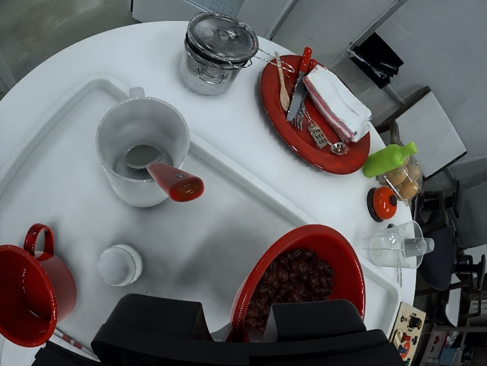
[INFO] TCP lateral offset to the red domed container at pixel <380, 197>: right by 10.0 inches
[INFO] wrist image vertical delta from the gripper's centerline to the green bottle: up by 2.8 inches
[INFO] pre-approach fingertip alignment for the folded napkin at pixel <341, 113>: right by 7.3 inches / up by 6.0 inches
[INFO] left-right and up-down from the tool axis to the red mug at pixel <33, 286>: left by 9.3 inches / down by 1.0 inches
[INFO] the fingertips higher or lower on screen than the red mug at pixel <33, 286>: lower
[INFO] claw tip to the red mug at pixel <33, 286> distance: 9.4 inches
